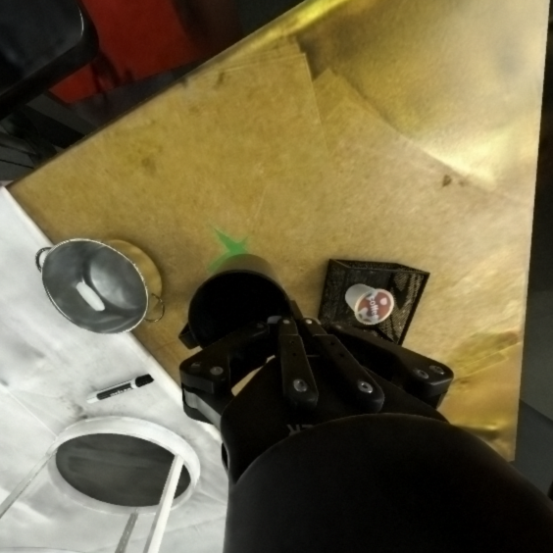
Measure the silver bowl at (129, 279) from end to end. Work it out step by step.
Actual span ≈ 12.6 cm
Edge pixels: (87, 238), (119, 334)
Span in the image = √((119 - 87)² + (334 - 238)²) = 101 px
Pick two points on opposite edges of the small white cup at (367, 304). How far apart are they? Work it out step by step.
Actual span ≈ 4.9 cm
Edge pixels: (363, 323), (372, 288)
Span in the image = √((372 - 363)² + (323 - 288)²) = 36 px
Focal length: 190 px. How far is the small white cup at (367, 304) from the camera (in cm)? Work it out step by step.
Depth = focal length · actual span / span in the image = 190 · 4.9 / 36 = 25.9 cm
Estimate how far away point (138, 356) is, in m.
0.305
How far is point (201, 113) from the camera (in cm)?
21.2
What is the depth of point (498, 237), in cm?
26.8
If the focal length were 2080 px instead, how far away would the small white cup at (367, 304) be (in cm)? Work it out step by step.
Depth = focal length · actual span / span in the image = 2080 · 4.9 / 36 = 283.1 cm
